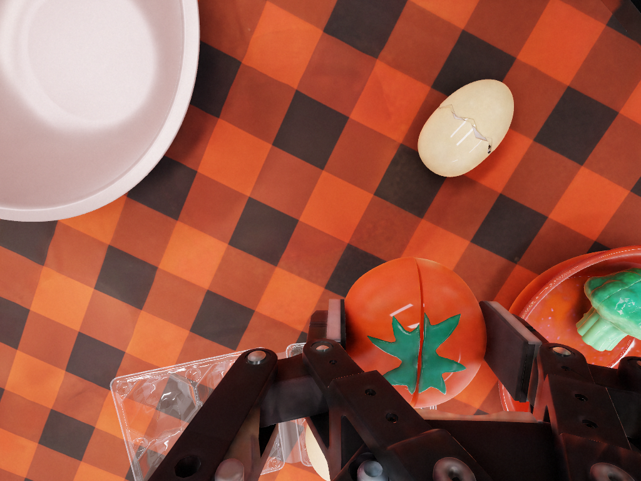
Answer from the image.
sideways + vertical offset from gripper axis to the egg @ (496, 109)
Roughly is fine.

2 in right, then 4 in up

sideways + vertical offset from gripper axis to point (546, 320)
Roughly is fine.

5 in right, then 2 in down

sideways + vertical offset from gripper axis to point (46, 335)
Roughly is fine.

10 in left, then 3 in down

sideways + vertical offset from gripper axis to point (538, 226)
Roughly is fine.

5 in right, then 1 in up

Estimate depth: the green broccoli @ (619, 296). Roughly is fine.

9 in

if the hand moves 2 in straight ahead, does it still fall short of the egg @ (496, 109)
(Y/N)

Y

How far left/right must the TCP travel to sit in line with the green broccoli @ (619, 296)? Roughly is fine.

6 in right

